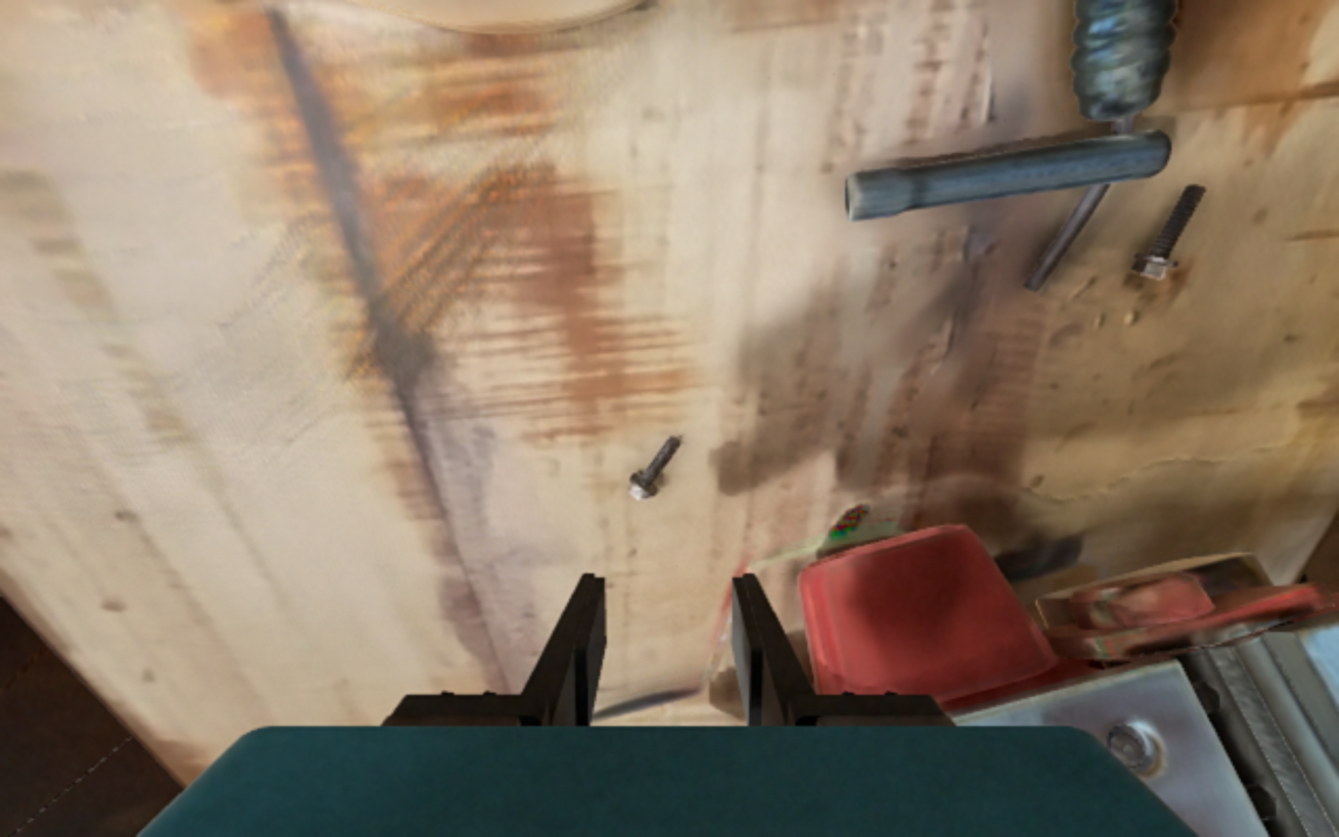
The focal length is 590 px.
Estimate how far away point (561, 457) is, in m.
0.229
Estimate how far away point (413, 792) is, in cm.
8.0
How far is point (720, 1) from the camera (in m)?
0.156
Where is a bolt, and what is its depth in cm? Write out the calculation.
Location: (643, 482)
Edge pixels: (633, 495), (677, 451)
Size in the image = sqrt((677 - 633)^2 + (495 - 451)^2) = 62 px
Real size: about 2.5 cm
Distance = focal length * real size / size in the image = 590 * 2.5 / 62 = 23.8 cm
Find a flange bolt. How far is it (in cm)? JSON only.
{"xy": [1168, 235], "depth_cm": 18.5}
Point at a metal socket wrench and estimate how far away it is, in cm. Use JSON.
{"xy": [971, 174], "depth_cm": 16.2}
